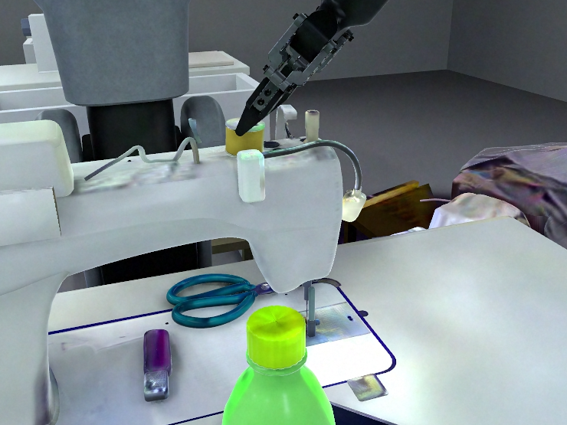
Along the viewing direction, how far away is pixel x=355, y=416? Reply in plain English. 50.9 cm, roughly.
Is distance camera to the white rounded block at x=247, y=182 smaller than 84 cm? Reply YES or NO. YES
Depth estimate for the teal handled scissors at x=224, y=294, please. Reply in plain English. It's about 70.4 cm away.
